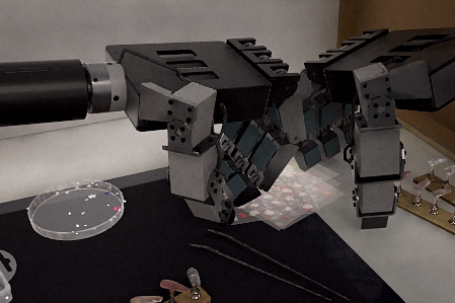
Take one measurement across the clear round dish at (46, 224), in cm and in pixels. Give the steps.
True size ≈ 10.1 cm
Edges: (30, 220), (123, 199)
Size in the image = √((123 - 30)² + (220 - 199)²) = 95 px
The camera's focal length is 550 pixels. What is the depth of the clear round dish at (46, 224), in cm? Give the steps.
Depth = focal length × true size / size in the image = 550 × 10.1 / 95 = 58.5 cm
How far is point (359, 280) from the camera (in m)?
0.487
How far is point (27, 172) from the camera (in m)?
0.674
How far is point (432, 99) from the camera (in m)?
0.433
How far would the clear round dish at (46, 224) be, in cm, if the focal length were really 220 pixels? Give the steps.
Depth = focal length × true size / size in the image = 220 × 10.1 / 95 = 23.4 cm
